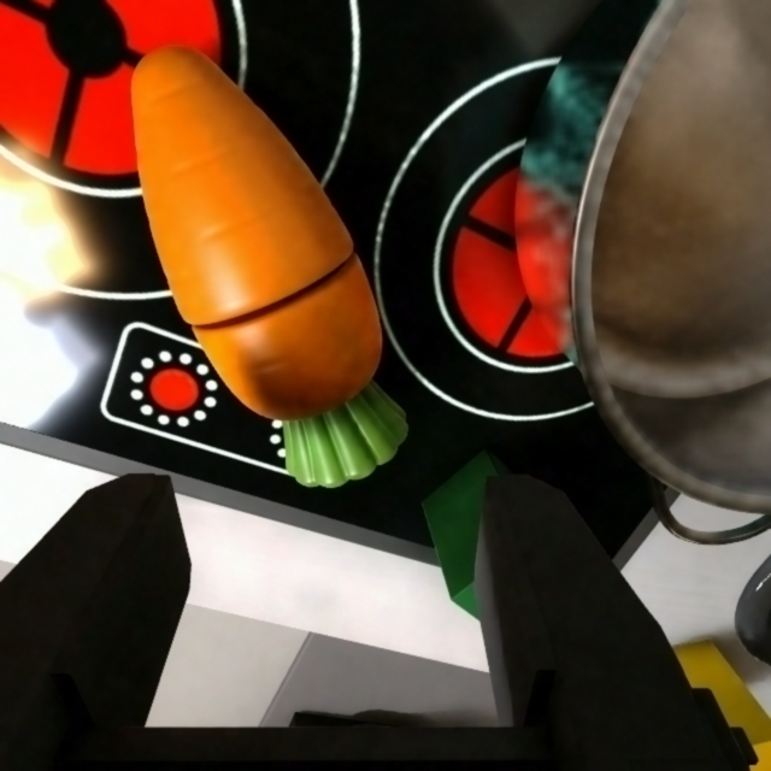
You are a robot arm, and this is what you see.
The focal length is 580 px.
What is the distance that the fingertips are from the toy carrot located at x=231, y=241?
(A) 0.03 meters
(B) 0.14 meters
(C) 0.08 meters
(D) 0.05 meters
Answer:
D
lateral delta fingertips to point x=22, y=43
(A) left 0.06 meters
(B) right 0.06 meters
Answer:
A
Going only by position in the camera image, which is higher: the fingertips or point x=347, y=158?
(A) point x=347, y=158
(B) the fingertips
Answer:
A
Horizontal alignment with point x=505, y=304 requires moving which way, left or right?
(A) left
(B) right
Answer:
B
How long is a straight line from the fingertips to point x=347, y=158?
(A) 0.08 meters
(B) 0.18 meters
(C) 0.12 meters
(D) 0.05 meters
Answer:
A
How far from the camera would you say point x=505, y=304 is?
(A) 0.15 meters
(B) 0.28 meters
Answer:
A
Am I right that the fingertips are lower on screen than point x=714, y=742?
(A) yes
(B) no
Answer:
B
